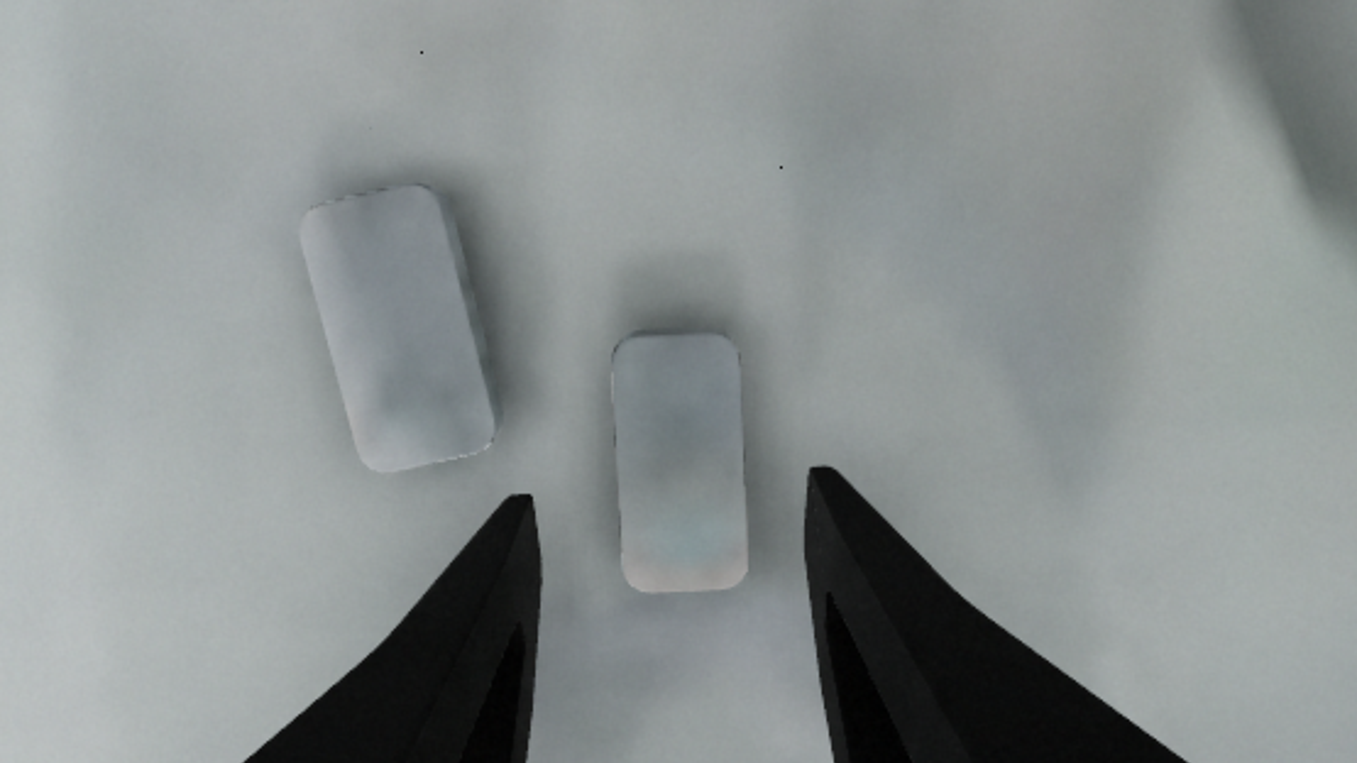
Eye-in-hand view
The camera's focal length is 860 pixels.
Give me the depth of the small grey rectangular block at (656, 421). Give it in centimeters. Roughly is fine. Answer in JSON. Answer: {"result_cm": 12}
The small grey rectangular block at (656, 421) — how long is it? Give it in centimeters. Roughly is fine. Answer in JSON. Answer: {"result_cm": 4}
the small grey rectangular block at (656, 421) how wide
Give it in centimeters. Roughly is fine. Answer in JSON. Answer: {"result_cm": 2}
